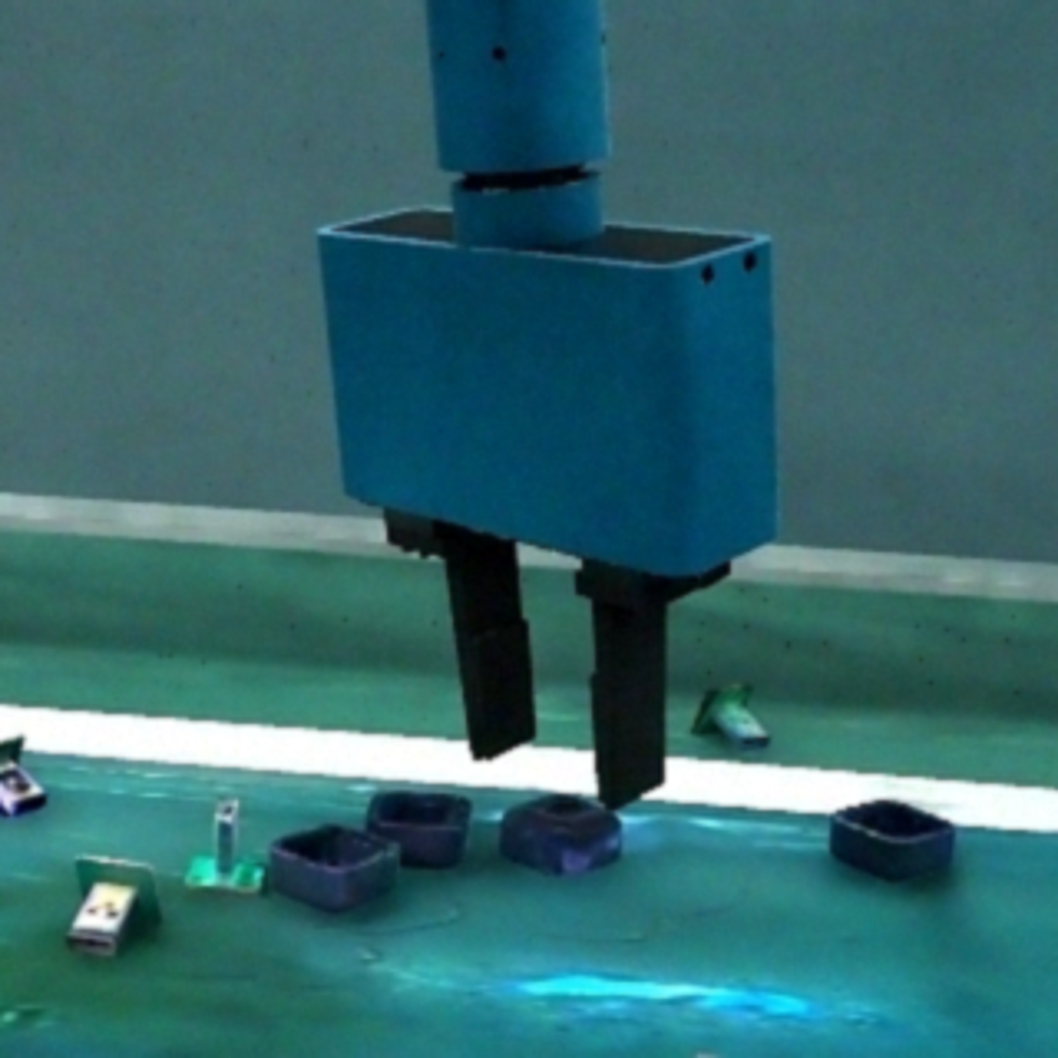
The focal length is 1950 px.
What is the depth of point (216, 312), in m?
1.068
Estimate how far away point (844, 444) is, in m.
1.038
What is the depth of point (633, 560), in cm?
52.1
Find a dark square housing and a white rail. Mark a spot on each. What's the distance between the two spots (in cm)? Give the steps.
Dark square housing: pixel (550, 831), depth ≈ 58.6 cm
White rail: pixel (315, 752), depth ≈ 67.9 cm
Offset across the image ≈ 7.7 cm
Depth offset = 67.9 - 58.6 = 9.3 cm
Total distance = sqrt(offset across the image^2 + depth offset^2) = sqrt(7.7^2 + 9.3^2) = 12.1 cm
